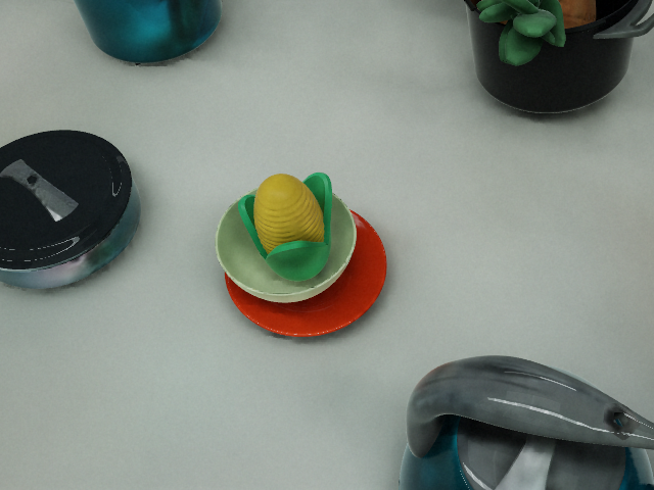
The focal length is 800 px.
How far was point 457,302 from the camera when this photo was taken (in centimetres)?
47.8

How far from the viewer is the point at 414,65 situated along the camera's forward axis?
597 millimetres

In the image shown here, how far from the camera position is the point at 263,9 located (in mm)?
646

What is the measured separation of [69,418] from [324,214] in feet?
0.602

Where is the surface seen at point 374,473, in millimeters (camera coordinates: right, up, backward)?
(25, -121, -421)

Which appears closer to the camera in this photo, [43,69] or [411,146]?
[411,146]

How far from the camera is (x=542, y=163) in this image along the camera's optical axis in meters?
0.535

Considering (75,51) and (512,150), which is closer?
(512,150)

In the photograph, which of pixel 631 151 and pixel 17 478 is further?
pixel 631 151

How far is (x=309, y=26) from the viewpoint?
24.83 inches

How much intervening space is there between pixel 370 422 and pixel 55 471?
0.173 m

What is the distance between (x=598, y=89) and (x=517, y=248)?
4.97 inches

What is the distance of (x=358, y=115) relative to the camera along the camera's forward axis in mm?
571

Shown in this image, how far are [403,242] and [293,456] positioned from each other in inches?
6.05

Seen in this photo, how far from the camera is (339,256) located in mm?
476

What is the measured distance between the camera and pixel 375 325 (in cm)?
47.3

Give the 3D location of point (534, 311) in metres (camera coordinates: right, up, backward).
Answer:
(0.124, -0.040, -0.471)
